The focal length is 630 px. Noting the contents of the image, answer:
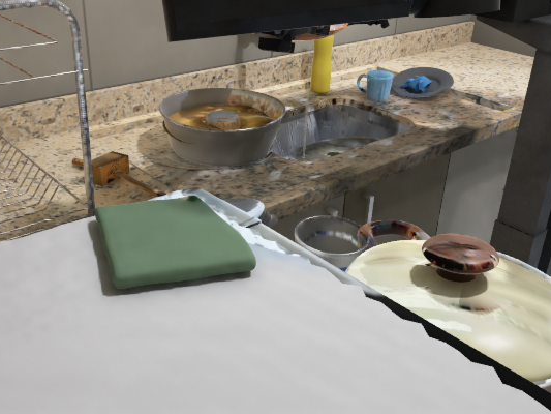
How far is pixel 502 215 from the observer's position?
1.101m

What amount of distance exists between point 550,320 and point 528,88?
525 millimetres

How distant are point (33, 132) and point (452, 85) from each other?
1192 mm

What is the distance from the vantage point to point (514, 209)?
1081 mm

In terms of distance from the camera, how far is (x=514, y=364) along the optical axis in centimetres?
54.4

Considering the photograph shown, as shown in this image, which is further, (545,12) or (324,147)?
(324,147)

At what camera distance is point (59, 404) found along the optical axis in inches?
14.91

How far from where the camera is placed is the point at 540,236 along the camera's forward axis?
1080 millimetres

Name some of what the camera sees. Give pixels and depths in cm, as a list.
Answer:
- green folded cloth [197, 248]: 51.3 cm
- metal dish rack [84, 125]: 91.0 cm

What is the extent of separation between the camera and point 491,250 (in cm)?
62.5

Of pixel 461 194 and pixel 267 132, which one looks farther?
pixel 461 194

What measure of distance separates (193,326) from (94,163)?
0.860 meters

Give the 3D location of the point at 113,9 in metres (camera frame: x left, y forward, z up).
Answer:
(0.377, 1.478, 0.458)

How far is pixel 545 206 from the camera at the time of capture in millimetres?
1051

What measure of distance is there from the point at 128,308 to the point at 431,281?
1.015ft

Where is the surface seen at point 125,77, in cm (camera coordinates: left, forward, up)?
(36.9, 156.5, 32.0)

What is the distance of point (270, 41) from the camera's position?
4.117 feet

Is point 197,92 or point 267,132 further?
point 197,92
